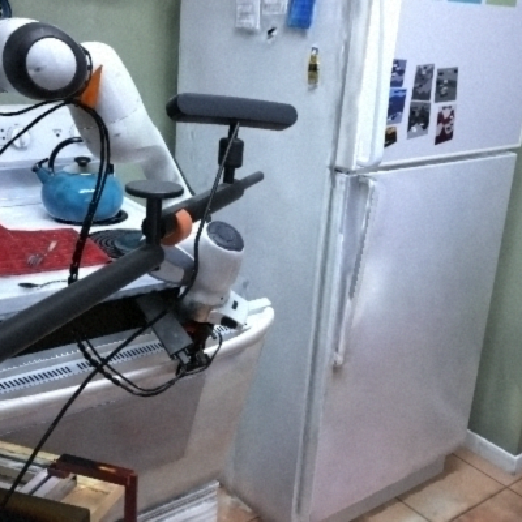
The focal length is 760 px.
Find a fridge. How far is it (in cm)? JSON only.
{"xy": [406, 401], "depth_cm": 223.7}
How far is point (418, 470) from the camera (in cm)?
241.2
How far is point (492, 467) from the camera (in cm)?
267.7
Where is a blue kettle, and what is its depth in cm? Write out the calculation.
Pixel: (68, 196)
Opposite edges: (40, 195), (86, 174)
Size in pixels = sqrt((86 - 40)^2 + (195 - 174)^2) = 51 px
Real size: about 12.5 cm
Depth = focal length * real size / size in pixels = 760 * 12.5 / 51 = 186.3 cm
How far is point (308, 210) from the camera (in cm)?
189.8
